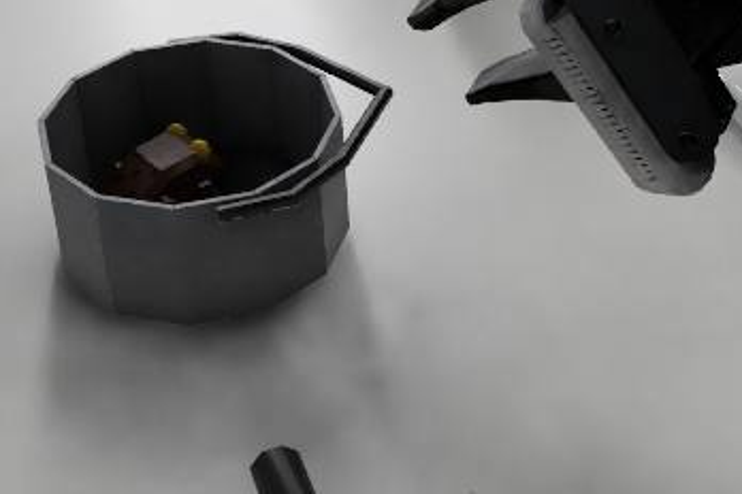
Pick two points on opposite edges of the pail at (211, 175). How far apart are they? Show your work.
True size: about 12.4 cm
Edges: (51, 206), (359, 148)
Apparent size = sqrt((359 - 51)^2 + (206 - 148)^2) = 313 px
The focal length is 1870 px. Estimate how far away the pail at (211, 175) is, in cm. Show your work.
Distance = focal length * true size / apparent size = 1870 * 12.4 / 313 = 74.1 cm
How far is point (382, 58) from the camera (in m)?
0.915
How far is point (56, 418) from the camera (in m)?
0.711
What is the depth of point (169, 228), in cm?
72.3
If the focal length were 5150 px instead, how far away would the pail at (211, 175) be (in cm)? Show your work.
Distance = focal length * true size / apparent size = 5150 * 12.4 / 313 = 204.0 cm
